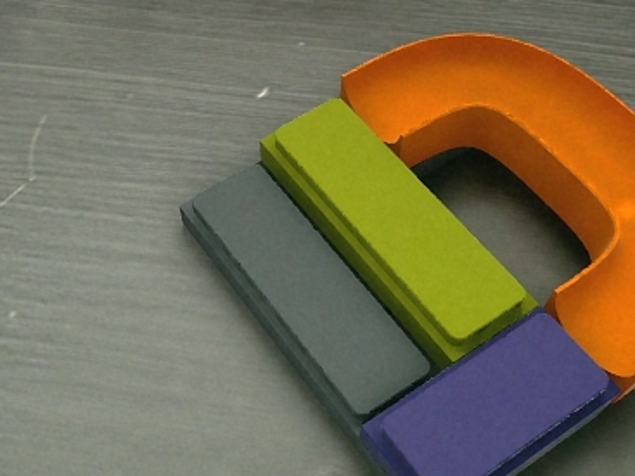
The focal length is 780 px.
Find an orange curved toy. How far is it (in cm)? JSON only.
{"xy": [623, 293], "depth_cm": 22.4}
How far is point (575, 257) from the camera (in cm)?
25.1
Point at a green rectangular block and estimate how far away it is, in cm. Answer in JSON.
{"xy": [400, 213], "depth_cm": 23.2}
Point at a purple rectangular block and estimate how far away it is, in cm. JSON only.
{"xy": [481, 390], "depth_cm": 20.6}
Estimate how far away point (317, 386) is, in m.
0.225
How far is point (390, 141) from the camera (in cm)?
24.8
